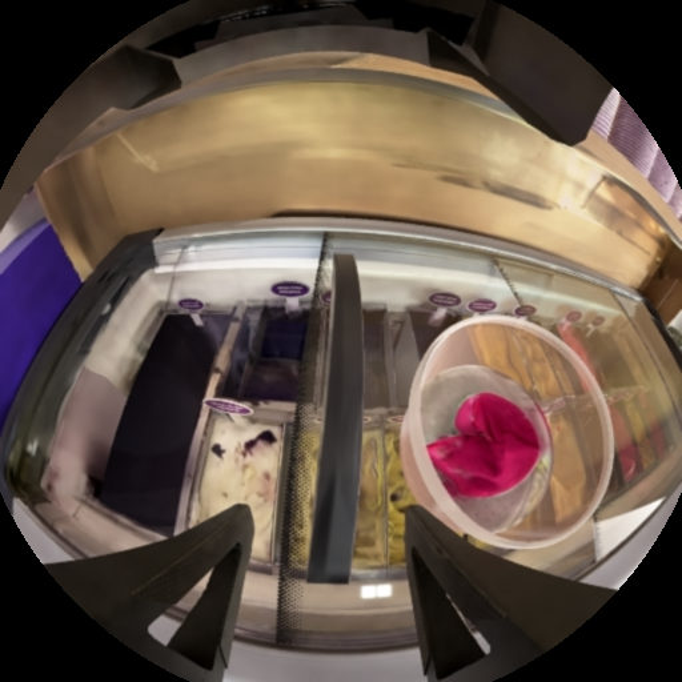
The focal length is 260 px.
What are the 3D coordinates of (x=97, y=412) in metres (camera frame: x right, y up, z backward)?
(-0.426, -0.125, -0.294)

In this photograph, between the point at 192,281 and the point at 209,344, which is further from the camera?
the point at 209,344

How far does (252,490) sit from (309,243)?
40.4 centimetres

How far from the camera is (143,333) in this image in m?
0.434

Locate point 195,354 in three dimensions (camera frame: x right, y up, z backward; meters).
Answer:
(-0.409, -0.039, -0.641)

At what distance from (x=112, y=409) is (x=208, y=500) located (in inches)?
10.47

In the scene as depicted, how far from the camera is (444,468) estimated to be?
168 millimetres

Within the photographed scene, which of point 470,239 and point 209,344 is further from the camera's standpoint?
point 209,344

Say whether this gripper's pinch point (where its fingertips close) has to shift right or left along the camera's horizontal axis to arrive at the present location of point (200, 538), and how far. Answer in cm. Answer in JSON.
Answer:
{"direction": "left", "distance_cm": 3.0}

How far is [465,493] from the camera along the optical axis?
0.155 metres

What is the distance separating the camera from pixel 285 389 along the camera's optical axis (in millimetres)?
403

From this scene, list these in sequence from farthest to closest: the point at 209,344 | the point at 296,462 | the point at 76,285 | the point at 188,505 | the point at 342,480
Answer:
the point at 209,344
the point at 76,285
the point at 188,505
the point at 296,462
the point at 342,480

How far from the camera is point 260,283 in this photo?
18.39 inches

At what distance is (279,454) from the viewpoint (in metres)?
0.322

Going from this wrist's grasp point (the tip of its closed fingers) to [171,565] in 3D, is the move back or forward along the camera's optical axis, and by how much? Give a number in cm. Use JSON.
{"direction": "back", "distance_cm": 4.5}

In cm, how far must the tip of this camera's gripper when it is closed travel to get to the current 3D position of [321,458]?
8.3

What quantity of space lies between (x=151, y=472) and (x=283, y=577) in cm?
48.4

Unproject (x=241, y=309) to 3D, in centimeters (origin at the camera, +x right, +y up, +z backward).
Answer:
(-19.1, 6.0, -46.7)

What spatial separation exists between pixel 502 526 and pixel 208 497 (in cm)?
34.6

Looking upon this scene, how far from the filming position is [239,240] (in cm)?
41.5

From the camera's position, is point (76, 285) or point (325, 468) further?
point (76, 285)

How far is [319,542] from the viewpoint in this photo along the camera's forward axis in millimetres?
131

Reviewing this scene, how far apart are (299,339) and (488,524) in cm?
43.4

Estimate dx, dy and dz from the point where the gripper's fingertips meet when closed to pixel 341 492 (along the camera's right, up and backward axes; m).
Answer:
(0.005, -0.035, -0.071)

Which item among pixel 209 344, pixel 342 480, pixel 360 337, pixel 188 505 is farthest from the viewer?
pixel 209 344

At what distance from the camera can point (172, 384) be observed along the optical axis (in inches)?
20.79

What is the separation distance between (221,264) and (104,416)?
14.37 inches
